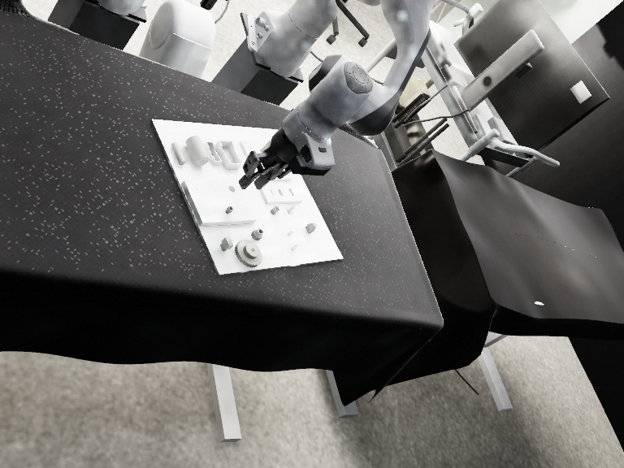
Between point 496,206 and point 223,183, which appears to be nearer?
point 223,183

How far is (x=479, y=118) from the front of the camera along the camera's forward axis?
2.488m

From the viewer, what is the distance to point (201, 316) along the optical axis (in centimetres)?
135.0

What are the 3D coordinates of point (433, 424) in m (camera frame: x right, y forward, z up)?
(0.494, 2.765, -0.774)

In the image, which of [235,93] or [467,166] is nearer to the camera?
[235,93]

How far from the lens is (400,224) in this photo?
188.0 centimetres

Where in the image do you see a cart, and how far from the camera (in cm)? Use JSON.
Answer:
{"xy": [522, 165], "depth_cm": 264.9}

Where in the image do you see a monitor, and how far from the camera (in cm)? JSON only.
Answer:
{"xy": [543, 71], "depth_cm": 238.7}

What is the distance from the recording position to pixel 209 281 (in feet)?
4.313

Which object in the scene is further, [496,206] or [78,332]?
[496,206]

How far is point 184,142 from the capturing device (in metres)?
1.483

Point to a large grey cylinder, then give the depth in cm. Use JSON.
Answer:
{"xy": [201, 155], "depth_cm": 144.9}

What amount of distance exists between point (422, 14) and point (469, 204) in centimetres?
99.0

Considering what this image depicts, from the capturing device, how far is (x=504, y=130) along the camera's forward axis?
8.489 ft

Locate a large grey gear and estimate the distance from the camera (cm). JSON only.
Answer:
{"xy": [251, 253], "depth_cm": 139.7}

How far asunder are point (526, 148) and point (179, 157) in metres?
1.379

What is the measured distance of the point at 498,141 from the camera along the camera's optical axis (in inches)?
92.60

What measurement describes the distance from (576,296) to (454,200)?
0.613 m

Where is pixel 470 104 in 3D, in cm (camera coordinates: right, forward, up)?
(58.7, 251.4, 47.9)

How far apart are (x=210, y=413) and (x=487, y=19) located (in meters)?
1.720

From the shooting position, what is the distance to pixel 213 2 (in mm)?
1240
